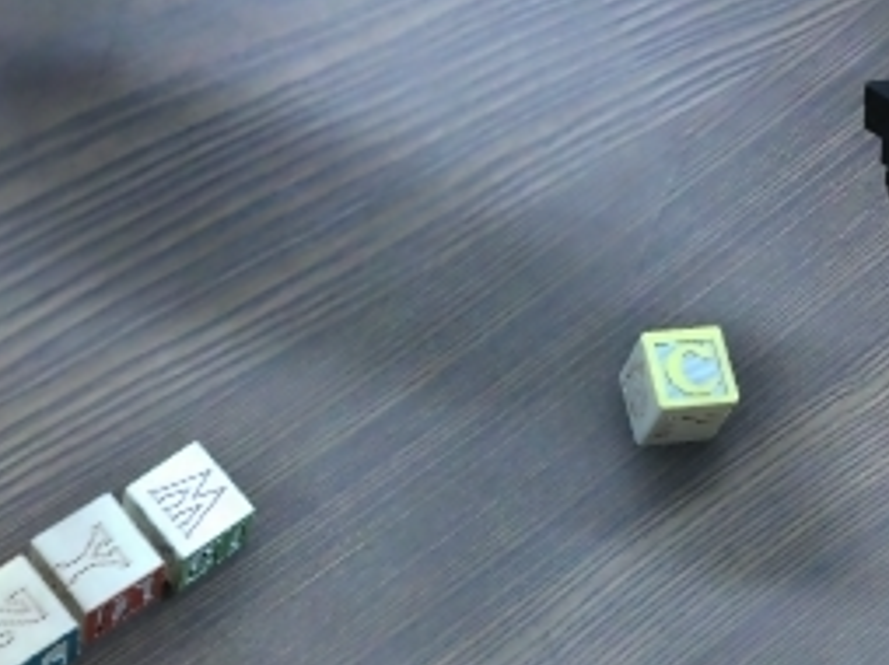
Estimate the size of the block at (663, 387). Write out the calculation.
Actual span ≈ 4.0 cm
Opposite edges: (623, 391), (734, 380)
Apparent span = sqrt((734 - 623)^2 + (391 - 380)^2) = 112 px
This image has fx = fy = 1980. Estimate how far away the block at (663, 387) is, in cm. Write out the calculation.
Depth = focal length * actual span / apparent span = 1980 * 4.0 / 112 = 70.7 cm
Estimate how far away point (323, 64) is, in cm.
74.2
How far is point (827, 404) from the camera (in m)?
0.72
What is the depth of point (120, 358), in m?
0.68
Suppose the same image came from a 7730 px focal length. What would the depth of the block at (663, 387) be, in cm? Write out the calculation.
Depth = focal length * actual span / apparent span = 7730 * 4.0 / 112 = 276.1 cm
